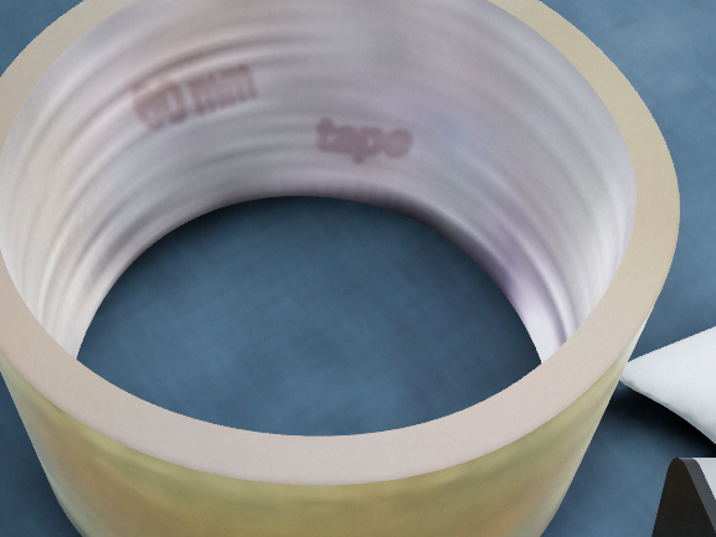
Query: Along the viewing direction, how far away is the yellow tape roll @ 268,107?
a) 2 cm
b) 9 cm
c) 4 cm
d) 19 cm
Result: d) 19 cm
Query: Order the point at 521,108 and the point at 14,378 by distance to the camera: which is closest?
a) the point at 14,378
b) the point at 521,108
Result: a) the point at 14,378
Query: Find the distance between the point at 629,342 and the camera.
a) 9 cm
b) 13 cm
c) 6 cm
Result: b) 13 cm
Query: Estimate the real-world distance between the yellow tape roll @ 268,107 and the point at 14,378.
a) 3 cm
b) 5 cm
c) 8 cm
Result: c) 8 cm
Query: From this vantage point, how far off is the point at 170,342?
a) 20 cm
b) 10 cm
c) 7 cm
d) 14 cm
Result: a) 20 cm
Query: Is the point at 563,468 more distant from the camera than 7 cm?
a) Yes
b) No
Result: a) Yes
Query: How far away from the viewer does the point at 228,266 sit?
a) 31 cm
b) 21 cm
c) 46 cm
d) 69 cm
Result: b) 21 cm
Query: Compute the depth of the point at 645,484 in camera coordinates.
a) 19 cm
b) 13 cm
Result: a) 19 cm
